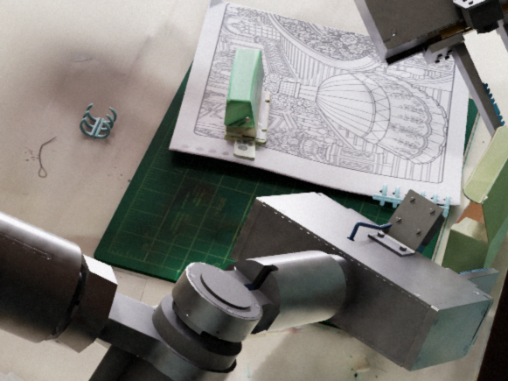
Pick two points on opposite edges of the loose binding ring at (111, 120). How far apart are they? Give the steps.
True size ≈ 2.3 cm
Opposite edges: (84, 115), (112, 127)
Size in pixels = √((112 − 84)² + (127 − 115)²) = 30 px
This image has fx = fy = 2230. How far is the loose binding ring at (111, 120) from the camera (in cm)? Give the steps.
Depth = focal length × true size ÷ size in pixels = 2230 × 2.3 ÷ 30 = 171.0 cm
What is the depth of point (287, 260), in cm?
131.0
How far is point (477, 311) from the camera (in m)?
1.402
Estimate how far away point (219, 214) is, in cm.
156.8
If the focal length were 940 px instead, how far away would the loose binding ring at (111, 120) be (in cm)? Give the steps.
Depth = focal length × true size ÷ size in pixels = 940 × 2.3 ÷ 30 = 72.1 cm
